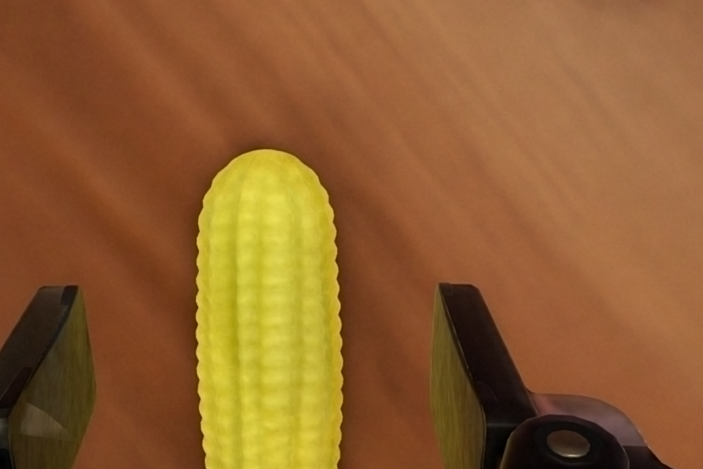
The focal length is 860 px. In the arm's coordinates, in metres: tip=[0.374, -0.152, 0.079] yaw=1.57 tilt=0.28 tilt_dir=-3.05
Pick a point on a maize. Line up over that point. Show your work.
Maize: at (292, 283)
Going straight down, the gripper lands at: (276, 282)
Offset right in the picture ≈ 0.003 m
Offset up in the picture ≈ -0.001 m
Picture right, in the arm's axes = (cos(yaw), sin(yaw)) = (cos(1.57), sin(1.57)) = (0.001, 1.000)
Picture up, in the arm's axes = (-sin(yaw), cos(yaw)) = (-1.000, 0.001)
Move = offset right × picture right + offset up × picture up = 0.003 × (0.001, 1.000) + (-0.001) × (-1.000, 0.001) = (0.001, 0.003) m
Goal = tip + move = (0.374, -0.152) + (0.001, 0.003) = (0.375, -0.149) m
Length of the move = √(0.001² + 0.003²) = 0.003 m
Lined up already (within 0.02 m)? 0.003 < 0.02, so yes
